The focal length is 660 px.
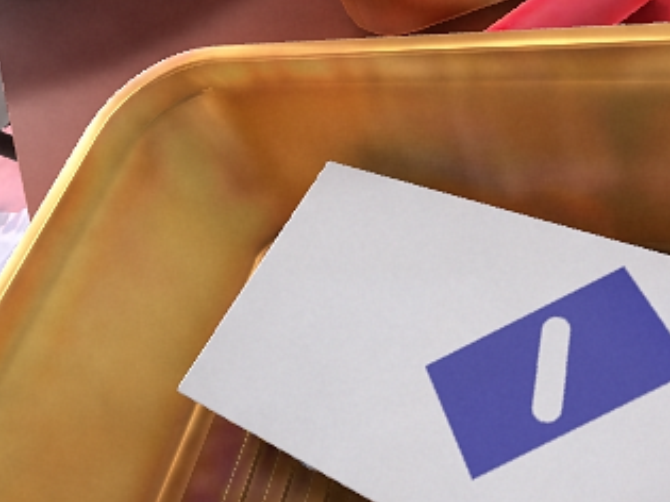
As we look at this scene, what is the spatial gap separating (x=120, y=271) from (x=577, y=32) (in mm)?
113

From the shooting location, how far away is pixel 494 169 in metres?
0.145

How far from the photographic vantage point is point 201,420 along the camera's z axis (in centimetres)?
16.9

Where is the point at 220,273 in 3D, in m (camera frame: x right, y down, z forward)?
(-0.029, 0.006, 0.181)

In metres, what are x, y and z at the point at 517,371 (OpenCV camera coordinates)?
(0.032, 0.021, 0.110)

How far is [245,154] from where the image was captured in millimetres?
175

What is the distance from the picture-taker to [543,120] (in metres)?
0.130

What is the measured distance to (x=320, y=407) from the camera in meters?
0.123

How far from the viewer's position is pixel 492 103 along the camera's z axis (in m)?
0.133

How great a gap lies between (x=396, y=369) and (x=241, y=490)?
0.055 metres

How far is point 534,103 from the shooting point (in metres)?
0.128

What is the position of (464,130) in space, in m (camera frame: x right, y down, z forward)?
(0.029, -0.026, 0.141)

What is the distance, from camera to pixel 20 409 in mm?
144

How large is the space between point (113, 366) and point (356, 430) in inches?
2.65

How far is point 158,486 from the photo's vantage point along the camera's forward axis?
163 mm
